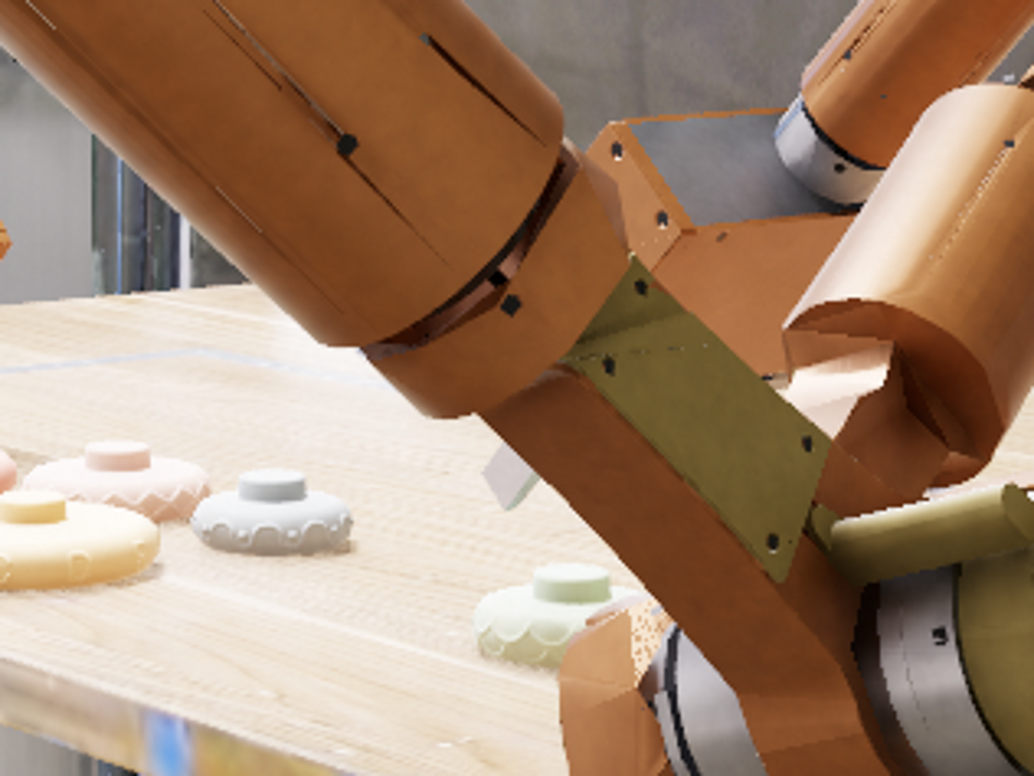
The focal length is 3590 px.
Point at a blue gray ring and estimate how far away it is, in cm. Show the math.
Pixel: (299, 525)
Endpoints: (196, 512), (350, 512)
Apparent size = 350 − 196 = 154 px
Actual size ≈ 5.9 cm
Distance = focal length × actual size ÷ apparent size = 3590 × 5.9 ÷ 154 = 137.5 cm
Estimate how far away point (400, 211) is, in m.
0.653
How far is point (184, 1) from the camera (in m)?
0.628
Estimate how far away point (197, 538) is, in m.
1.390
